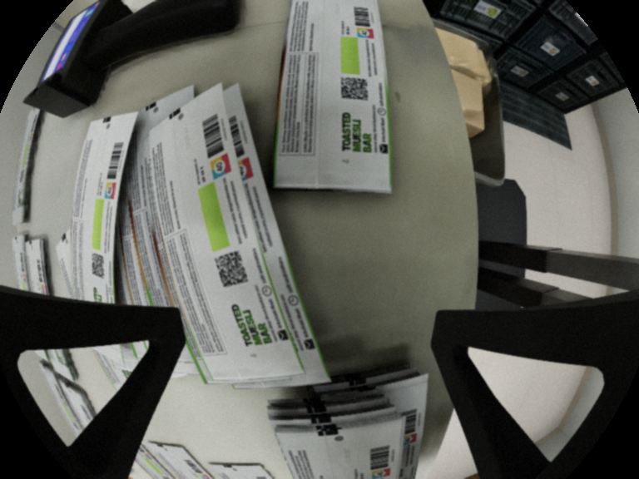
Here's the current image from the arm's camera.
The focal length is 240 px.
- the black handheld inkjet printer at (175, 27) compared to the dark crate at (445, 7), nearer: The black handheld inkjet printer.
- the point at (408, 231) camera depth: 16.2cm.
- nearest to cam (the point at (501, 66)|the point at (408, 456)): The point at (408, 456).
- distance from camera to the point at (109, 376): 17.1cm.
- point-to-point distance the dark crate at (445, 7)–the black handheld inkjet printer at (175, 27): 106.2cm.
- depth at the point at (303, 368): 13.3cm.
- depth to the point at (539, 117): 88.5cm.
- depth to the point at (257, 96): 15.8cm.
